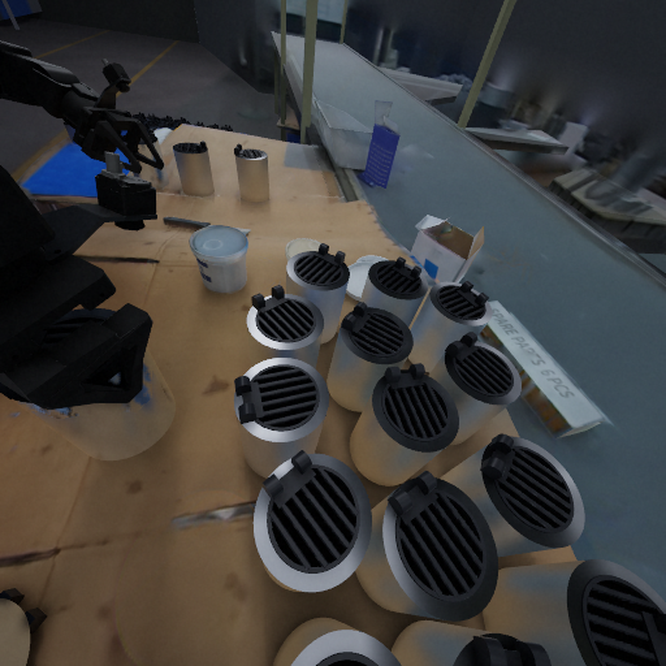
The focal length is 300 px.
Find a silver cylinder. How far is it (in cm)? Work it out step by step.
Location: (327, 502)
Endpoints: (253, 520), (371, 520)
Size in pixels = 371 - 253 = 118 px
Real size ≈ 8.2 cm
Depth = focal length * real size / size in pixels = 300 * 8.2 / 118 = 20.8 cm
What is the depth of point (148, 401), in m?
0.244
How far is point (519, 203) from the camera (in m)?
1.118
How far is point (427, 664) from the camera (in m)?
0.191
